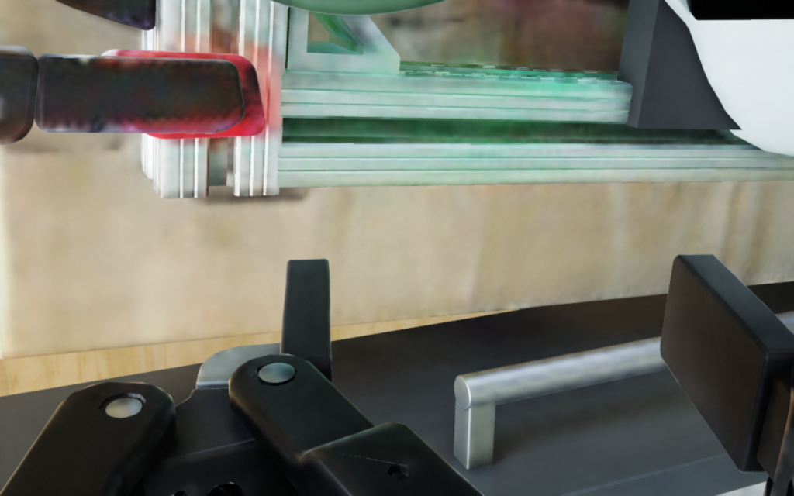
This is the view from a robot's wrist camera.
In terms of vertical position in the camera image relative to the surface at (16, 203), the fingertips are further down.
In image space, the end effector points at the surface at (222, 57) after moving up.
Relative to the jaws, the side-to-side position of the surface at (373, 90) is 14 millimetres to the left.
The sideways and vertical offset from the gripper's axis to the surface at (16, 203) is 130 millimetres to the left and 27 millimetres down.
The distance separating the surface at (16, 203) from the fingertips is 189 millimetres.
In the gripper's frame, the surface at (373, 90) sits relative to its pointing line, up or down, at 8 millimetres up.
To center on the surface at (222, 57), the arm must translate left.
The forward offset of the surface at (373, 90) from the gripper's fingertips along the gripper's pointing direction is 133 millimetres.
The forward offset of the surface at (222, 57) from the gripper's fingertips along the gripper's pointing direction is 112 millimetres.
